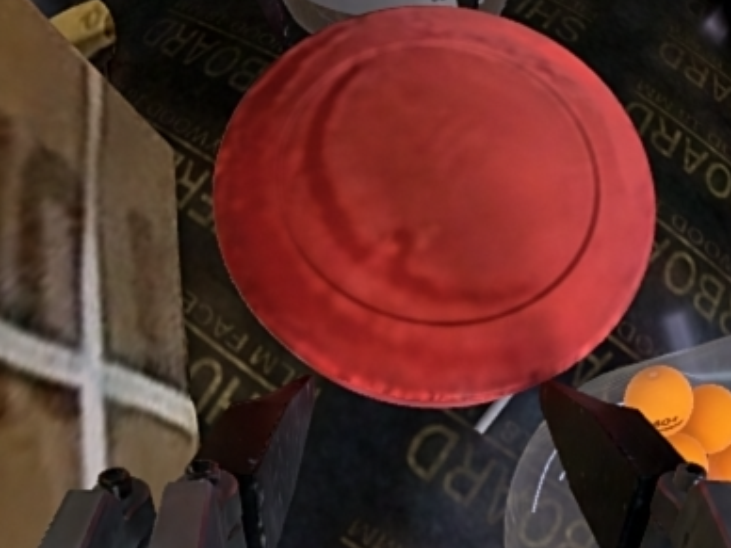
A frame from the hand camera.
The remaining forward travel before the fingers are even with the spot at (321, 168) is 1.4cm.
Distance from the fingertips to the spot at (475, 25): 11.3cm.
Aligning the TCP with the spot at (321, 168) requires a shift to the left.
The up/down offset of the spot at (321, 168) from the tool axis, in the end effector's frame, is 5.7cm up.
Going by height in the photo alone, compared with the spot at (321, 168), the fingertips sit lower.
